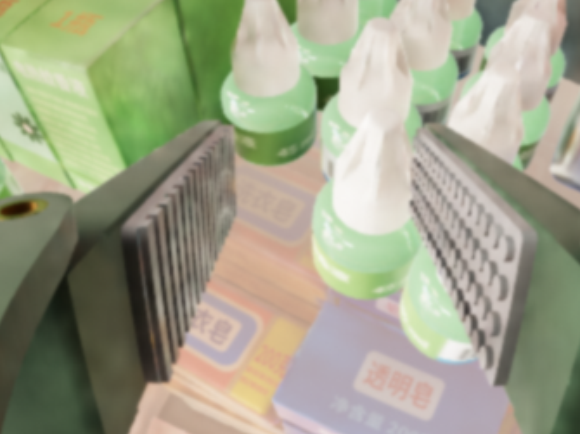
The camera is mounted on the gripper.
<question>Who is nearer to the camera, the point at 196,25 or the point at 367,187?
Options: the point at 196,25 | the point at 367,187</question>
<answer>the point at 367,187</answer>
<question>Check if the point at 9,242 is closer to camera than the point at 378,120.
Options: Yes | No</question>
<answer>Yes</answer>
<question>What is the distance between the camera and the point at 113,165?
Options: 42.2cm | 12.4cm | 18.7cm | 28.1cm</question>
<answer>18.7cm</answer>
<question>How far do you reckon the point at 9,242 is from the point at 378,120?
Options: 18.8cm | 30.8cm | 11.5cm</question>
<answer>11.5cm</answer>
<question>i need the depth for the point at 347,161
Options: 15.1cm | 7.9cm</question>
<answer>15.1cm</answer>
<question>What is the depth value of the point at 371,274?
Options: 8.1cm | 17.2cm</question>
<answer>17.2cm</answer>
